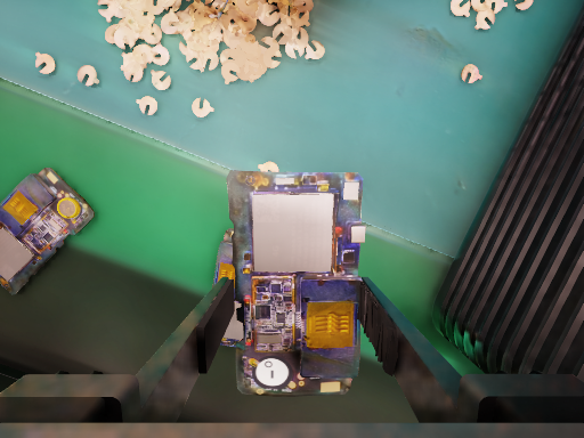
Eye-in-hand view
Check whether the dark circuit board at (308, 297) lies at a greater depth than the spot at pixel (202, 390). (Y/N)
N

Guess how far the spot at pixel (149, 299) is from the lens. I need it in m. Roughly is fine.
0.27

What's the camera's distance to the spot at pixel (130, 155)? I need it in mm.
258

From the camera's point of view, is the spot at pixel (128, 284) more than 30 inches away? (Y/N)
N

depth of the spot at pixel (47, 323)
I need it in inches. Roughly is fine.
11

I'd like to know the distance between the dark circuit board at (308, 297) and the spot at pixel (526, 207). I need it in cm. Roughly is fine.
21

